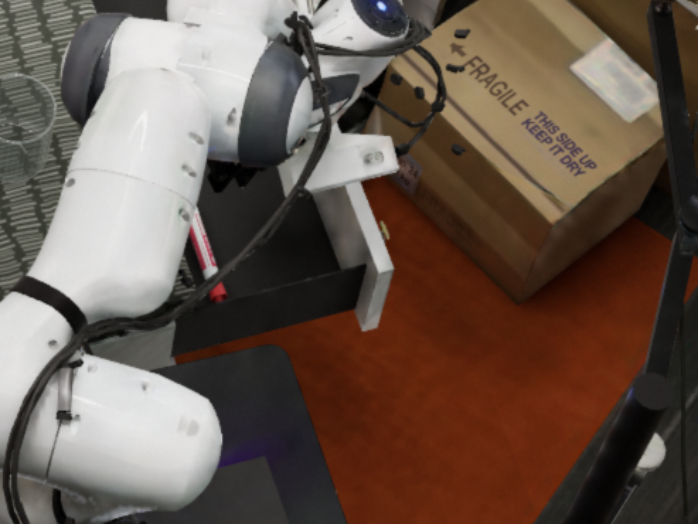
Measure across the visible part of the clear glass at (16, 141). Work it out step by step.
Real size ≈ 11.5 cm
Edge pixels: (16, 73), (16, 182)
Size in pixels = 182 − 73 = 109 px
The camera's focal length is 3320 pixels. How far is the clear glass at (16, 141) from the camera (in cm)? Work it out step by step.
Distance = focal length × real size / size in pixels = 3320 × 11.5 / 109 = 350.3 cm
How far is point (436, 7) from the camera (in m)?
4.184
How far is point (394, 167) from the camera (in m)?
3.364
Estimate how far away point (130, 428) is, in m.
2.622
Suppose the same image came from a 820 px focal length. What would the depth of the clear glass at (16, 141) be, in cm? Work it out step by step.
Distance = focal length × real size / size in pixels = 820 × 11.5 / 109 = 86.5 cm
